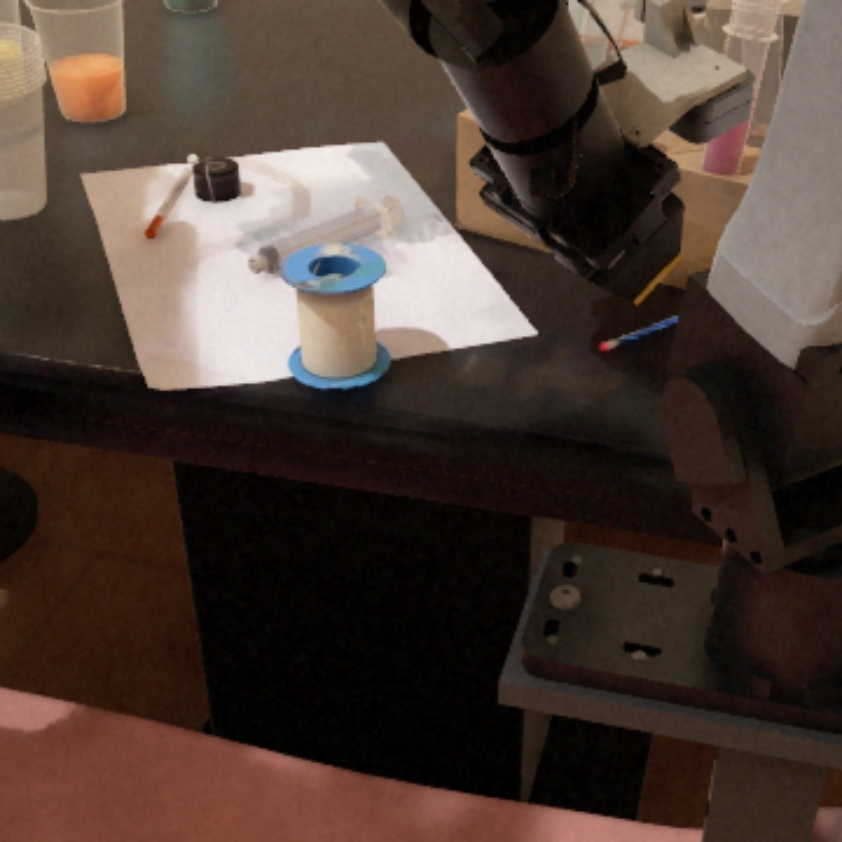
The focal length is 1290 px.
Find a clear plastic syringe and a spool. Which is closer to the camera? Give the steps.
Clear plastic syringe: pixel (375, 216), depth: about 81.3 cm
Spool: pixel (319, 354), depth: about 67.1 cm
Depths: 67.1 < 81.3
Answer: spool
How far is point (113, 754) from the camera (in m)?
0.81
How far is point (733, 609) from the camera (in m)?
0.47
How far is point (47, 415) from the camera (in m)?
0.69
